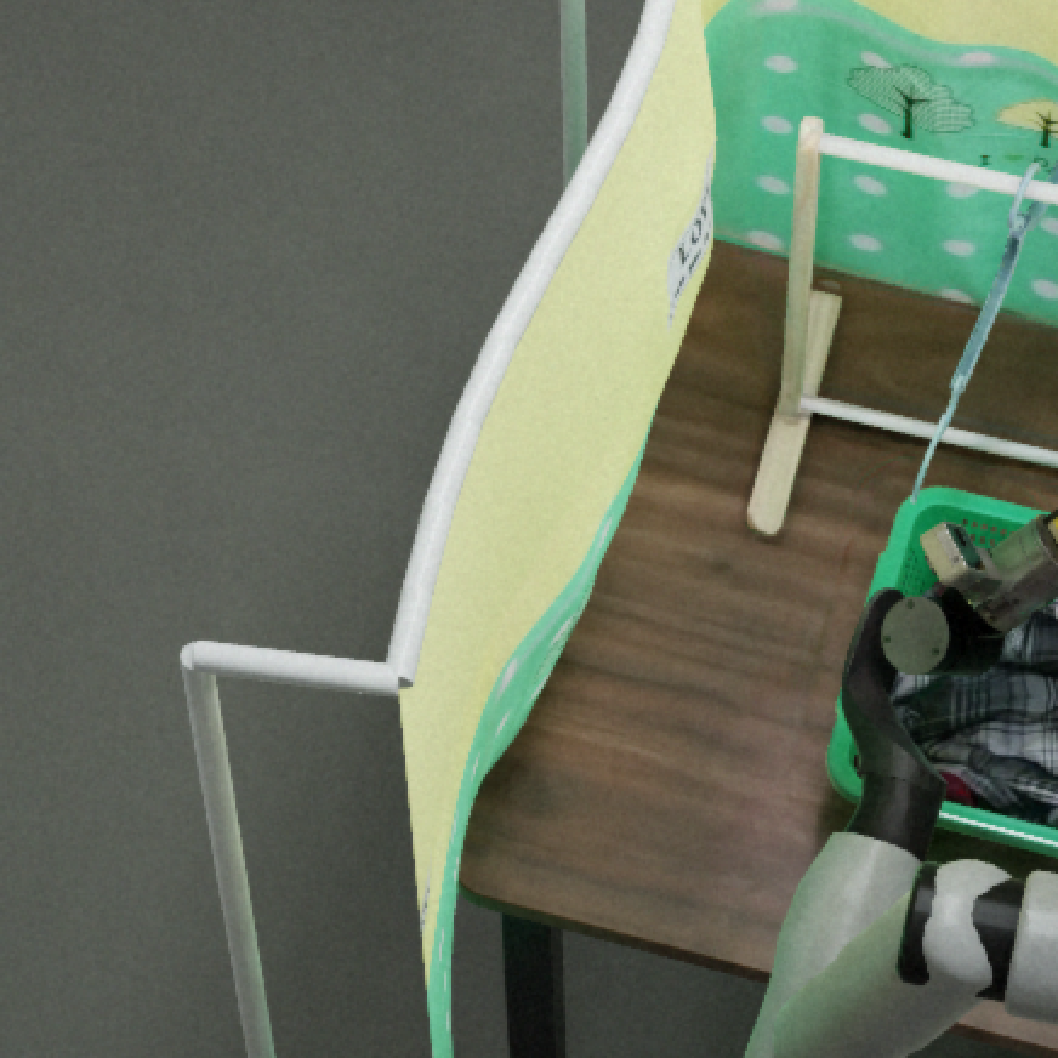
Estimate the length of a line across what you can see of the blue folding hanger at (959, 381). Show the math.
Physical size ~ 23.7 cm
Opposite edges: (911, 502), (1030, 206)
Size in pixels = sqrt((1030 - 911)**2 + (502 - 206)**2) = 319 px
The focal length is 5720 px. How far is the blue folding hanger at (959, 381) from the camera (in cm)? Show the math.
Depth = focal length * physical size / size in pixels = 5720 * 23.7 / 319 = 425.0 cm
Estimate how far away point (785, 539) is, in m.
4.523
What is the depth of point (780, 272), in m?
4.641
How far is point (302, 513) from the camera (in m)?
5.333
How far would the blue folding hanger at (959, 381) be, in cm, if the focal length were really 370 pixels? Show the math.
Depth = focal length * physical size / size in pixels = 370 * 23.7 / 319 = 27.5 cm
